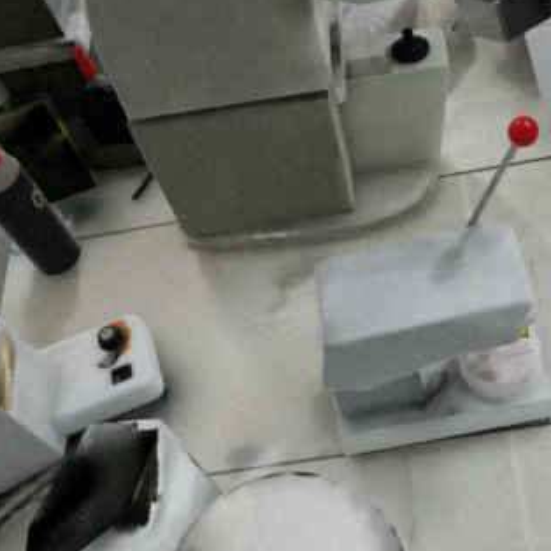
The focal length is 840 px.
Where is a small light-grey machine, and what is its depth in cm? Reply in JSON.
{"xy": [381, 323], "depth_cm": 58.0}
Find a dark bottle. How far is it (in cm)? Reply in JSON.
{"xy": [16, 199], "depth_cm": 81.0}
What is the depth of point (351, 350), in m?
0.589
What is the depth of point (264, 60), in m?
0.684
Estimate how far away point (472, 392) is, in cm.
71.1
